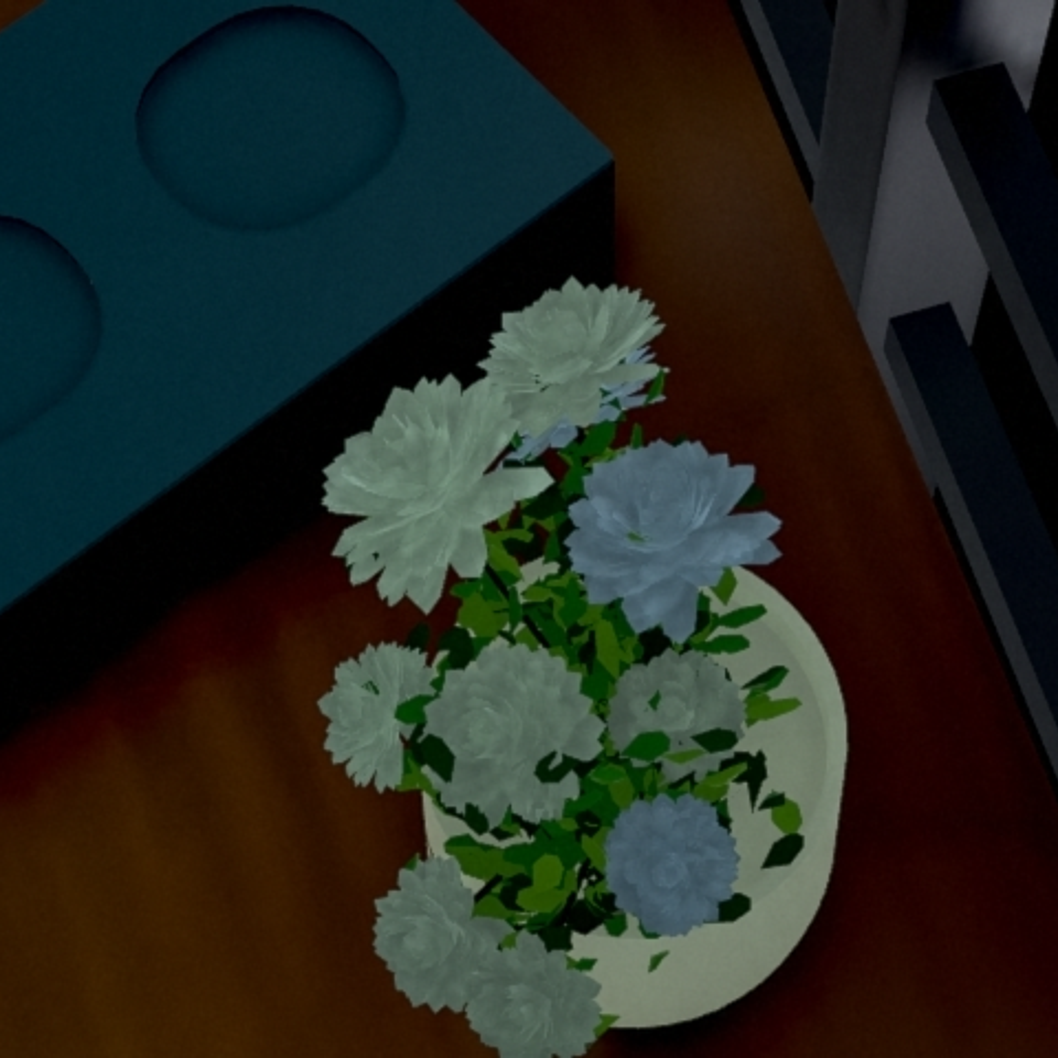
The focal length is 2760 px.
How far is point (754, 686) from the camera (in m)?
0.644
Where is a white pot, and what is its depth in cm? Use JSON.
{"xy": [686, 717], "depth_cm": 62.3}
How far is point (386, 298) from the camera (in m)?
0.747
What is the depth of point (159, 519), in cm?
73.6
